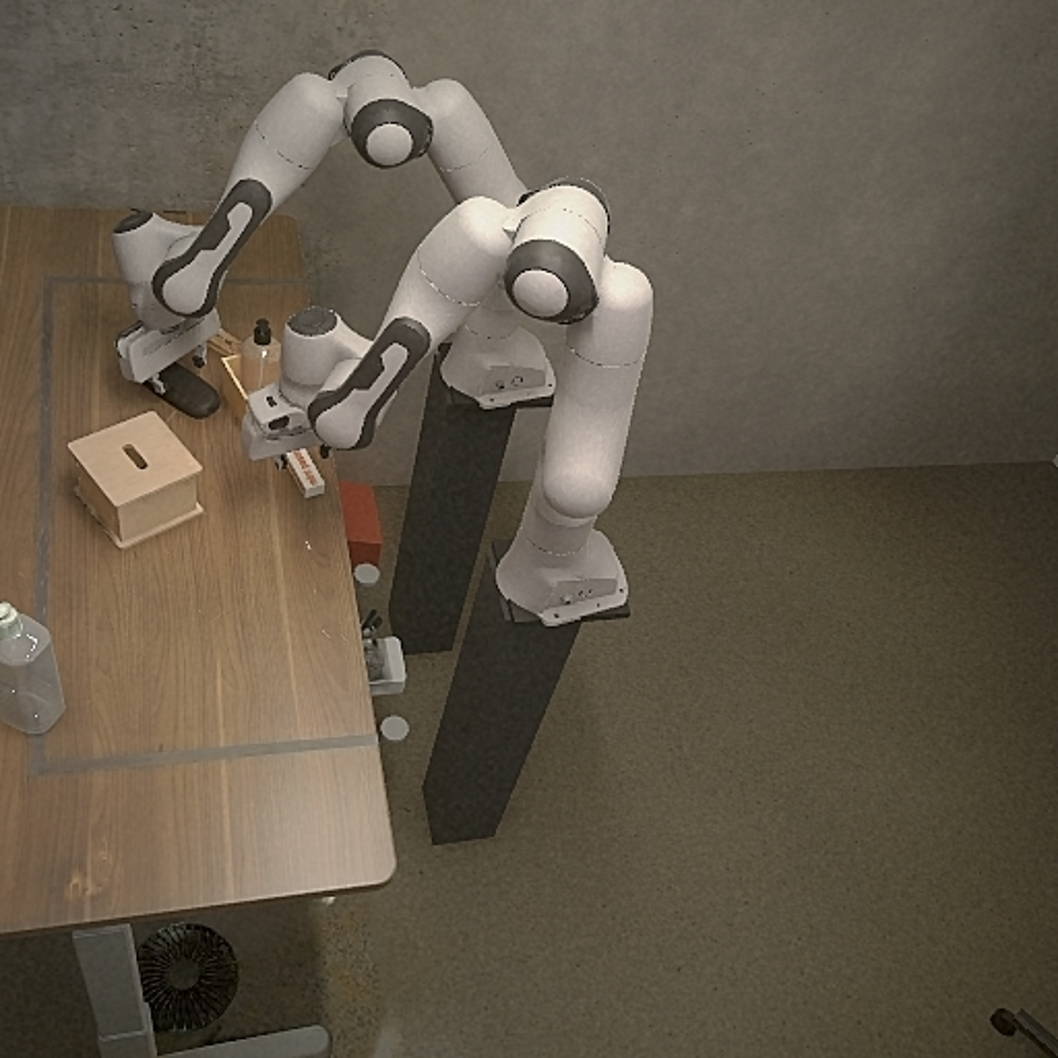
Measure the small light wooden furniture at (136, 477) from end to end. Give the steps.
True size ≈ 18.5 cm
Endpoints: (113, 425), (162, 533)
Apparent size = √((162 - 113)² + (533 - 425)²) = 119 px
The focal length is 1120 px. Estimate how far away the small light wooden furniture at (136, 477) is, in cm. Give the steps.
Depth = focal length × true size / apparent size = 1120 × 18.5 / 119 = 174.1 cm
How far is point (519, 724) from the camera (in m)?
2.131
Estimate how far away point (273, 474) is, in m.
1.932
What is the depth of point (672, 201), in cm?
261.8
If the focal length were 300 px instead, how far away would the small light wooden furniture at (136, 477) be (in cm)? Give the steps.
Depth = focal length × true size / apparent size = 300 × 18.5 / 119 = 46.6 cm
